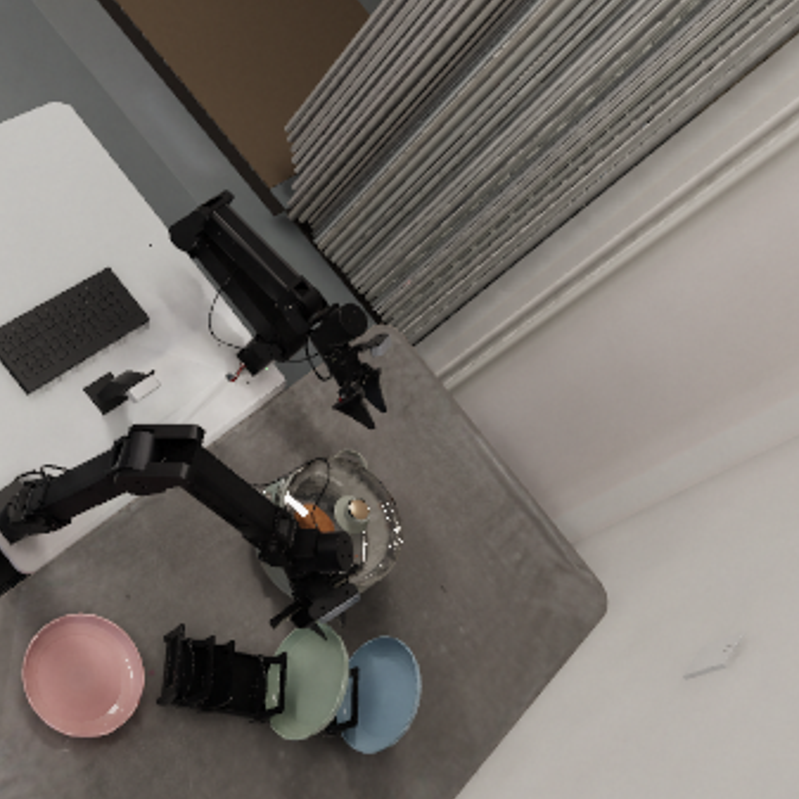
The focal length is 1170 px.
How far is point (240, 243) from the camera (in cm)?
207.1
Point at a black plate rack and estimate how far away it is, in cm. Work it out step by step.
Position in the image: (221, 672)
Edge pixels: (216, 713), (230, 640)
Size in the image = √((230 − 216)² + (713 − 640)²) = 74 px
Actual size ≈ 11.9 cm
Depth = focal length × actual size ÷ size in the image = 1170 × 11.9 ÷ 74 = 188.1 cm
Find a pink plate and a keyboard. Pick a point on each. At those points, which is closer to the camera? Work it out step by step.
Pink plate: pixel (84, 672), depth ≈ 186.4 cm
Keyboard: pixel (103, 309), depth ≈ 212.8 cm
Comparison: 186.4 < 212.8
Closer: pink plate
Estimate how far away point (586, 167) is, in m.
2.783
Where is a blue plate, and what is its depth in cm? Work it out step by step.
Position in the image: (387, 662)
Edge pixels: (377, 751), (388, 637)
Size in the image = √((388 − 377)² + (751 − 637)²) = 115 px
Actual size ≈ 19.1 cm
Depth = focal length × actual size ÷ size in the image = 1170 × 19.1 ÷ 115 = 194.3 cm
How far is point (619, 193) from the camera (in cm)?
282.5
